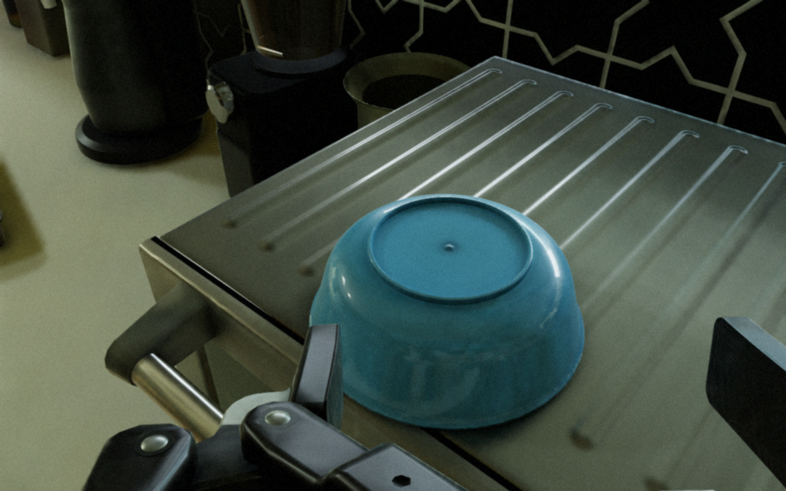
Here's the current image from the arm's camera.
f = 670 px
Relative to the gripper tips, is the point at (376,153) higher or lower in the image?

higher

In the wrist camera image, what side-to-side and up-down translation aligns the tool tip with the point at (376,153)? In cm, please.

left: 3.6; up: 0.6

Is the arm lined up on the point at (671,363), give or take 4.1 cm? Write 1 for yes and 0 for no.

0

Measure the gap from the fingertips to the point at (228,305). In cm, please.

16.4

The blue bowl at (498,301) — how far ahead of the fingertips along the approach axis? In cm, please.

7.0

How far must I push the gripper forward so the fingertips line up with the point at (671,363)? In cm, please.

8.6

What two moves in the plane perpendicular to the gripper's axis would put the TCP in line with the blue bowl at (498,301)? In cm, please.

right: 0.9; down: 2.0

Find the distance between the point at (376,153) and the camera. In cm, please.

39.7

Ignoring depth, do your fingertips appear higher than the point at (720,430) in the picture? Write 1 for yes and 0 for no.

1

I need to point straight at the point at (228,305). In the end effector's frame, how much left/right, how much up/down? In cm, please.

left: 10.1; down: 4.2

